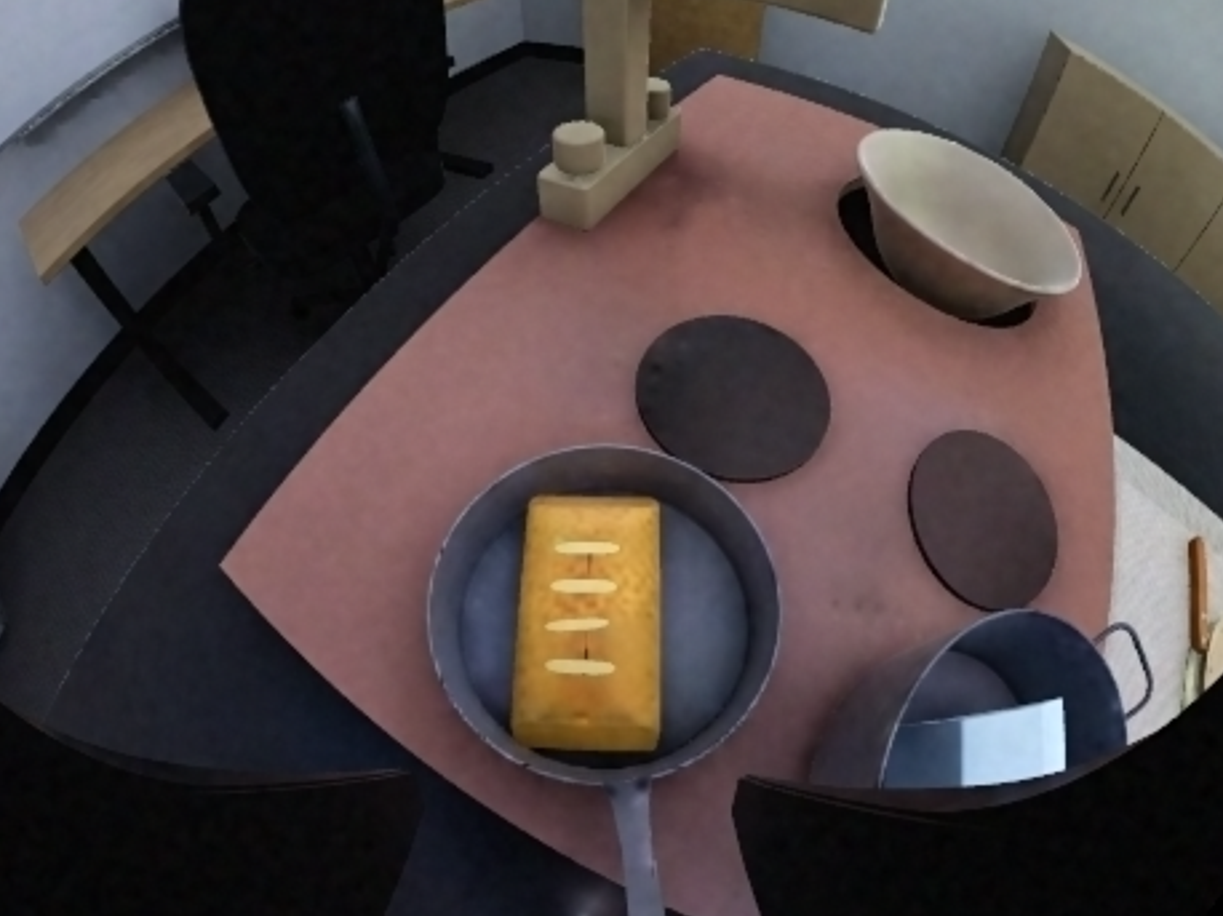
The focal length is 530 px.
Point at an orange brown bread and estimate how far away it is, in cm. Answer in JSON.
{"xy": [591, 623], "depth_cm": 16.3}
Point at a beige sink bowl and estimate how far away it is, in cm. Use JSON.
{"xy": [949, 206], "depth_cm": 35.3}
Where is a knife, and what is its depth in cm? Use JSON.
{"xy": [1194, 548], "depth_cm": 21.6}
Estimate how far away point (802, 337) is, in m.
0.274
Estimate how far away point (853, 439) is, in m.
0.241
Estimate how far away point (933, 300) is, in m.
0.309
